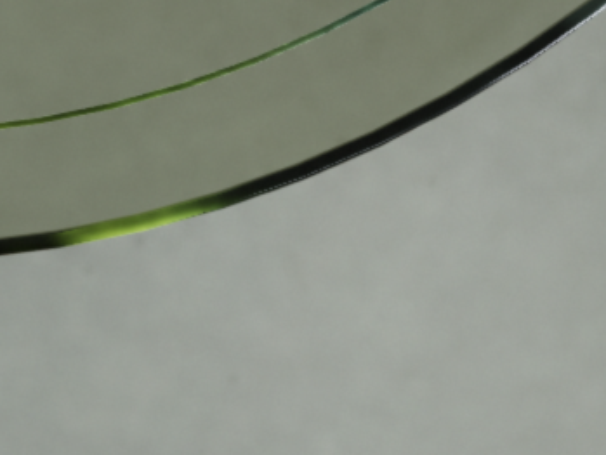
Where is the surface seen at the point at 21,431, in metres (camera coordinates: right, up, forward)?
(-0.057, -0.041, 0.323)

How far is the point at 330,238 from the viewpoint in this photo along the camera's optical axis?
32.9 cm

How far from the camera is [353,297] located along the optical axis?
13.02 inches

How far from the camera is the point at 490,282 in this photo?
335 millimetres

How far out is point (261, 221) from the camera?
0.33 metres

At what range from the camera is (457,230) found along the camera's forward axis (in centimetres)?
33.3

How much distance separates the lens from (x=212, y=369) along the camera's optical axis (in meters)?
0.33

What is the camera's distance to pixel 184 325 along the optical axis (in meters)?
0.33

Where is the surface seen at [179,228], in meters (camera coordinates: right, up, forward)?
(-0.025, 0.000, 0.324)

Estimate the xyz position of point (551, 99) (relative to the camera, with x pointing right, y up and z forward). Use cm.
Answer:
(4.9, 2.5, 33.3)

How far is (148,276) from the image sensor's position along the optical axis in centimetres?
32.4

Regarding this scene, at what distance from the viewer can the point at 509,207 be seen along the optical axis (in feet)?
1.09
